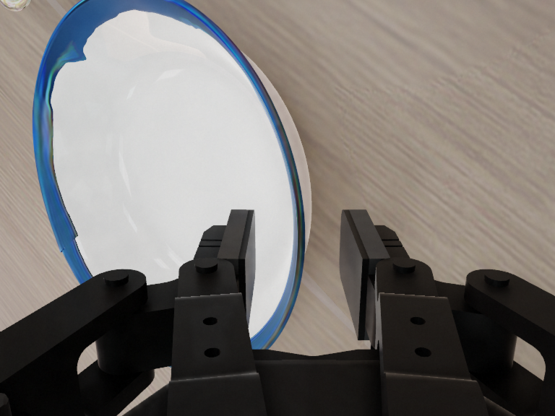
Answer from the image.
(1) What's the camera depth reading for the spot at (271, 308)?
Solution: ~19.1 centimetres
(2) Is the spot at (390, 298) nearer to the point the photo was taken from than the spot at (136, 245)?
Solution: yes
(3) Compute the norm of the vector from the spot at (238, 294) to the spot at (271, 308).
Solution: ~9.2 centimetres
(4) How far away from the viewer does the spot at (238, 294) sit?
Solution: ~10.1 centimetres
